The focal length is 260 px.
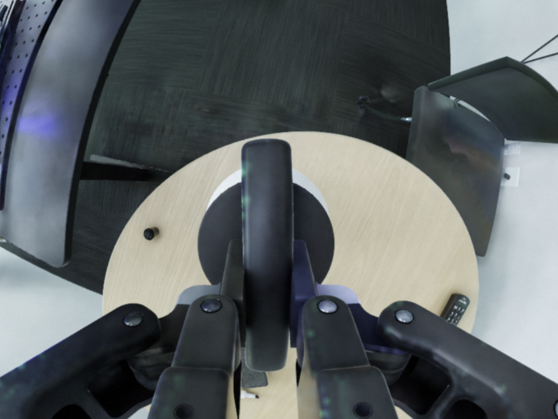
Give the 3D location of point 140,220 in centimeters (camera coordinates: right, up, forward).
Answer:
(-21.7, -1.6, 37.0)

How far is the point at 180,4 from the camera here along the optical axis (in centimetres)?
95.2

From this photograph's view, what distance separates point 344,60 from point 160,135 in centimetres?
87.8

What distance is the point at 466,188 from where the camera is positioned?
26.33 inches

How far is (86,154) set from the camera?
100.0 centimetres

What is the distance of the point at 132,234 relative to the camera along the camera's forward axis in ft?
1.219

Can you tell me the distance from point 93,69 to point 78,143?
0.096m

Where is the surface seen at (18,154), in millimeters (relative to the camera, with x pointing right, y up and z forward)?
(-368, 84, 233)

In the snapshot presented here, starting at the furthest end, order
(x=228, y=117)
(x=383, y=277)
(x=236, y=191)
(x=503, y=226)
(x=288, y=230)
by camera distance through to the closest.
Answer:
(x=228, y=117) → (x=503, y=226) → (x=383, y=277) → (x=236, y=191) → (x=288, y=230)

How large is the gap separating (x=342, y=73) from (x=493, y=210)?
822 mm

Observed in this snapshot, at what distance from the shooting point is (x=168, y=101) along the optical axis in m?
1.004

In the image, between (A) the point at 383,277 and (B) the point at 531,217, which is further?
(B) the point at 531,217

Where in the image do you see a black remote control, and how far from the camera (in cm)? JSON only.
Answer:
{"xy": [452, 310], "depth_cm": 38.9}

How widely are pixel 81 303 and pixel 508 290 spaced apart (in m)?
1.698

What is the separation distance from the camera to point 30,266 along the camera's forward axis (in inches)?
39.05

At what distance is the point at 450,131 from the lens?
654mm

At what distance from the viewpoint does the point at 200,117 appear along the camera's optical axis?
3.344 ft
